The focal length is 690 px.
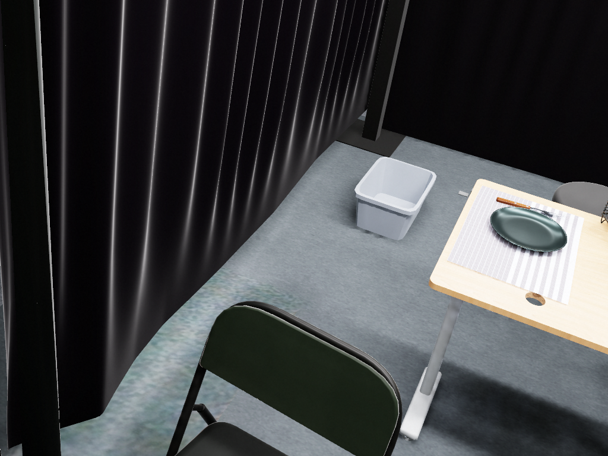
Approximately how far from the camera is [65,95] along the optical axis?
1.237m

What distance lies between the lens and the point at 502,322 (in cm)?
260.3

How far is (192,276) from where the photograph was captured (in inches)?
87.29

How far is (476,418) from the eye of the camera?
2.193m

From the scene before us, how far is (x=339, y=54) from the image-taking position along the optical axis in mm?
2938

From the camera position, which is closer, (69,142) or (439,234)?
(69,142)

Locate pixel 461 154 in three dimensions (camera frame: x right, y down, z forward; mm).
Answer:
(845, -393, 3706)

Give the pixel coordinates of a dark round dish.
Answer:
(512, 219)

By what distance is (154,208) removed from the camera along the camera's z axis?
1807 mm

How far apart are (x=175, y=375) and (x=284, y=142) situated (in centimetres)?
93.4

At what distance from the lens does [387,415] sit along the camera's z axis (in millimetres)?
1273

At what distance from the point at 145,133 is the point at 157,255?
1.681 ft

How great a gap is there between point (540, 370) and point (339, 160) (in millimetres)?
1500

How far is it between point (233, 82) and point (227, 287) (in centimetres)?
86.2

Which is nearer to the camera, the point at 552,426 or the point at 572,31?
the point at 552,426

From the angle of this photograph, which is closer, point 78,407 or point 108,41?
point 108,41

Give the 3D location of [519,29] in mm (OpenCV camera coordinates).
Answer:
(1025, -943, 3284)

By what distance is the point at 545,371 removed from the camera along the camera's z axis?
2.414 meters

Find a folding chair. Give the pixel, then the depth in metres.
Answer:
[325, 372], 1.321 metres
